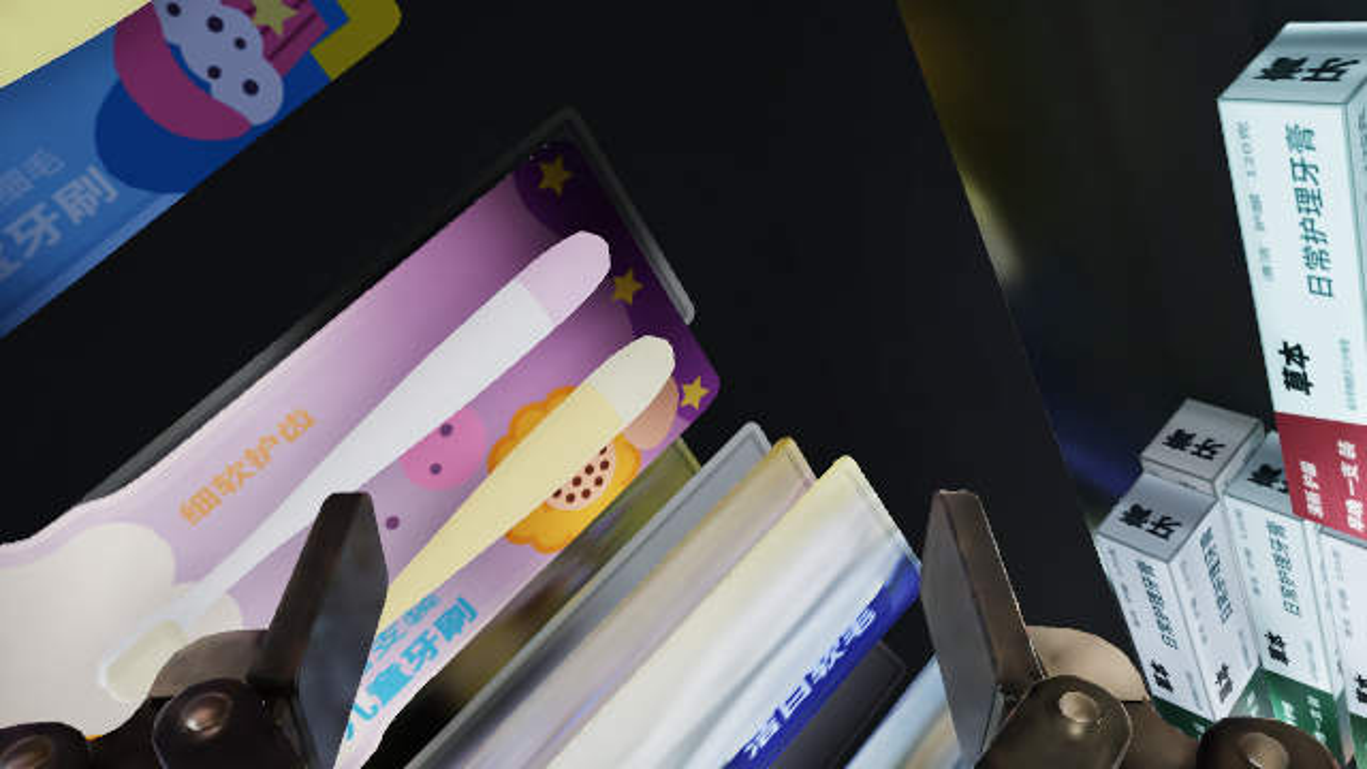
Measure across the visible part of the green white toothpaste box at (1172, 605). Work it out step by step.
Actual size ≈ 6.1 cm
Edges: (1126, 621), (1240, 584)
Size in pixels = sqrt((1240 - 1126)^2 + (621 - 584)^2) = 120 px
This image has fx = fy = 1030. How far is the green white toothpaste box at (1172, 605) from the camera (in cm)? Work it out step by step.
Depth = focal length * actual size / size in pixels = 1030 * 6.1 / 120 = 52.4 cm
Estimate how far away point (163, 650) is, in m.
0.20
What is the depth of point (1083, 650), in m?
0.13
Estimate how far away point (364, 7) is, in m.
0.25
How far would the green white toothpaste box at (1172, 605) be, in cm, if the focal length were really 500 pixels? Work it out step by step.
Depth = focal length * actual size / size in pixels = 500 * 6.1 / 120 = 25.4 cm
